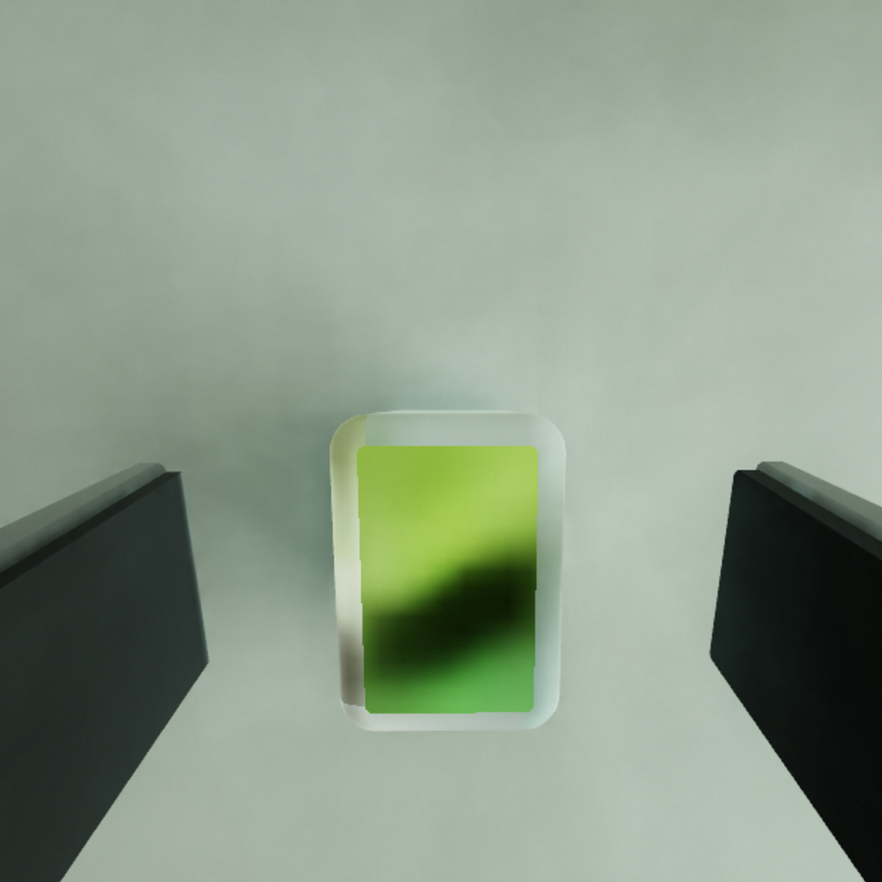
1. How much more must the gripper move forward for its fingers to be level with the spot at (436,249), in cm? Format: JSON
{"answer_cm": 6.0}
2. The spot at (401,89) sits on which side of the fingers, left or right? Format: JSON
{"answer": "left"}
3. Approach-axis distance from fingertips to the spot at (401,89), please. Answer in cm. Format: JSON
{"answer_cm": 6.5}
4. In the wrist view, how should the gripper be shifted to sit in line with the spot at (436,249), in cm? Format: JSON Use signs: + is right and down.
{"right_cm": -0.5, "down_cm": -4.4}
